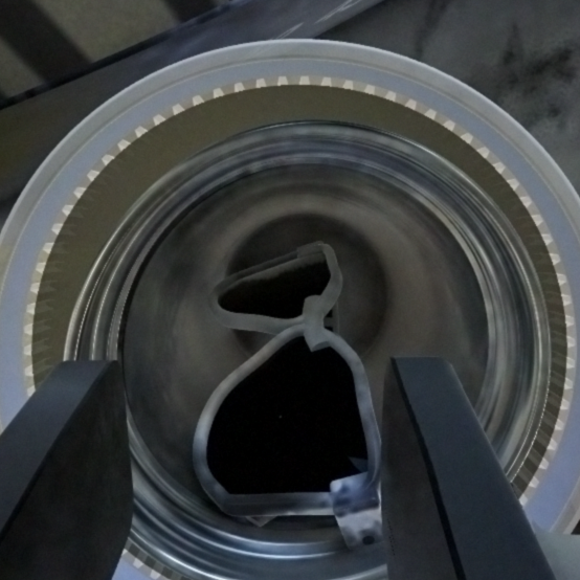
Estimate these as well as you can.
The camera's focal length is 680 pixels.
How far do you reckon the white framed glasses at (294, 370) is from the spot at (369, 339) in millimetres?
about 87 millimetres
What is the direct line distance between the spot at (254, 132) and the spot at (171, 308) in millimetres?
about 77 millimetres
Please determine how far apart the spot at (313, 485) and the spot at (155, 269) are. In millimetres, please.
about 61 millimetres
What's the distance to the spot at (313, 485) from the camera position in millimetres?
about 150 millimetres
